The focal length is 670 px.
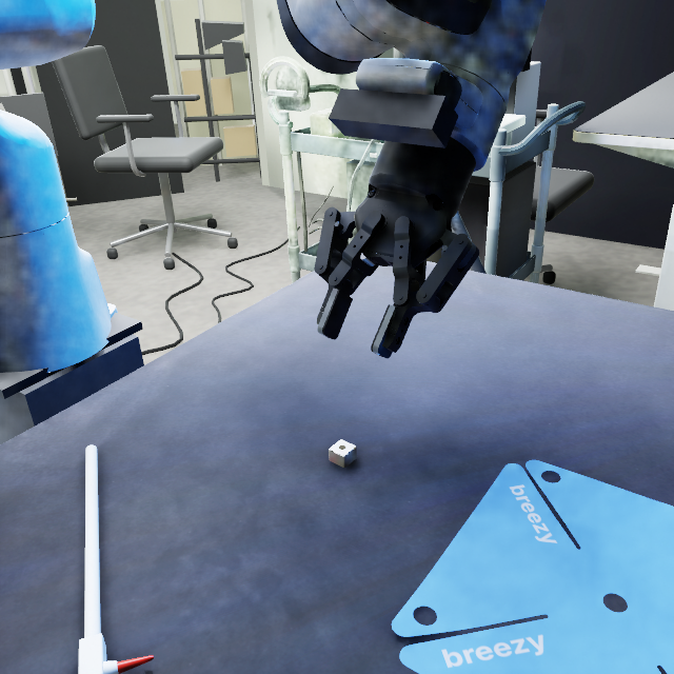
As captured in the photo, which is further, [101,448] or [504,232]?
[504,232]

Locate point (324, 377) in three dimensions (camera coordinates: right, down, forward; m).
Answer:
(-0.012, 0.039, 0.650)

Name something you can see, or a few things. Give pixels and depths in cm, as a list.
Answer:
- small white block [343, 454]: 52.3 cm
- white stick [90, 662]: 36.9 cm

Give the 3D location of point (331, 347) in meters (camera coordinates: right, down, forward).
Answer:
(-0.006, 0.011, 0.704)

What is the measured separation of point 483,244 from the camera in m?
1.639

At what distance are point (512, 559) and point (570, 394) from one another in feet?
0.707

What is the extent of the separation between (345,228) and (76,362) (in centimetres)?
32.8

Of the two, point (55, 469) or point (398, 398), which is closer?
point (55, 469)

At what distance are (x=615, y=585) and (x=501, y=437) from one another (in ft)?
0.523

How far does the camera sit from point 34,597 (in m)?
0.427

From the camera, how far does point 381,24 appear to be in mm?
492

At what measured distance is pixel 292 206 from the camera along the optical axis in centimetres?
185.6

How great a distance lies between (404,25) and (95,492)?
0.414 meters

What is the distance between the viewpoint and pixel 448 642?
1.261 feet

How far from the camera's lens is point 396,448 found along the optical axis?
0.547 meters

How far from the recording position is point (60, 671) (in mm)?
380

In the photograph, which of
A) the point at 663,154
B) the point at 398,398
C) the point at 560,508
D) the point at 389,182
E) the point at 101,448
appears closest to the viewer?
the point at 560,508

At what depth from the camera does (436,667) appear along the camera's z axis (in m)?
0.371
